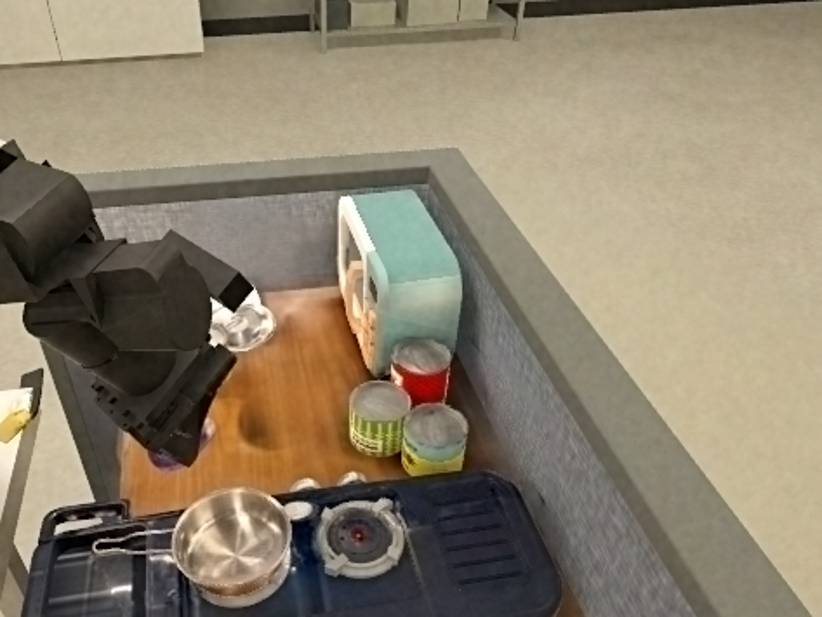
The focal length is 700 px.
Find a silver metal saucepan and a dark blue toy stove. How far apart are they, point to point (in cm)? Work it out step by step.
Silver metal saucepan: pixel (235, 548), depth ≈ 59.0 cm
Dark blue toy stove: pixel (329, 616), depth ≈ 54.9 cm
Difference in the image plane ≈ 8.9 cm
Depth difference = 59.0 - 54.9 = 4.1 cm
Distance = sqrt(difference in the image plane^2 + depth difference^2) = sqrt(8.9^2 + 4.1^2) = 9.8 cm
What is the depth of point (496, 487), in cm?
64.6
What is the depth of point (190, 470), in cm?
72.5
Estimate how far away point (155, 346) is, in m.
0.449
